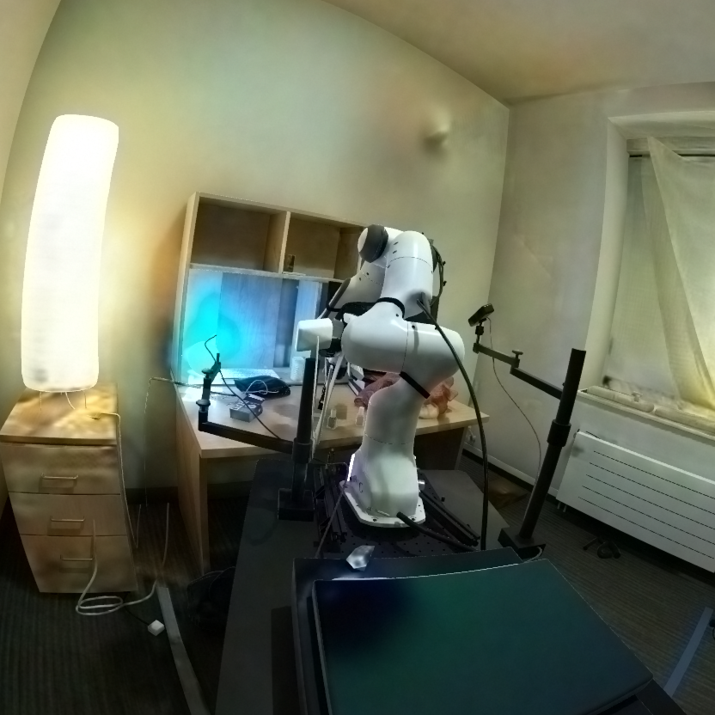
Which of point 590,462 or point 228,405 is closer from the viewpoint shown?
point 228,405

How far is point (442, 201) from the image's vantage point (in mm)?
2354

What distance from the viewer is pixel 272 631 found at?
0.494m

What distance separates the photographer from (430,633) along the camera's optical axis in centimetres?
37.8

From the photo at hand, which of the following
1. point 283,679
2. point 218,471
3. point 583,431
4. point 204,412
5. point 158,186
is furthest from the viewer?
point 583,431

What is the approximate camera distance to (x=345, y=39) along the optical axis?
5.486 ft

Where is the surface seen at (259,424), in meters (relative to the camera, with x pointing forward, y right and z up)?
(1.294, -0.323, -0.227)

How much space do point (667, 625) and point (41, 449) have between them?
8.313 ft

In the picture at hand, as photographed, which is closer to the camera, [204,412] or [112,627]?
[204,412]

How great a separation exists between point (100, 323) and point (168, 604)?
3.887 ft

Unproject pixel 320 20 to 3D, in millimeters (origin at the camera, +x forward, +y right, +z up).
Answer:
(1564, -209, 1759)

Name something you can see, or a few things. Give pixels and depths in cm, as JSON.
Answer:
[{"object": "dark rectangular panel", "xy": [446, 701], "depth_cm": 28.3}]

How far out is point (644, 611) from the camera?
128.0cm

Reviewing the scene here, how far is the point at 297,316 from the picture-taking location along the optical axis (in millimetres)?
1923

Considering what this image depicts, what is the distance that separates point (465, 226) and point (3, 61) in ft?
8.819

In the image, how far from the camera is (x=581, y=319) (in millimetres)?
2214

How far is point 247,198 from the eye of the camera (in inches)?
66.62

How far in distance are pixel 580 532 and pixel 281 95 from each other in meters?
2.911
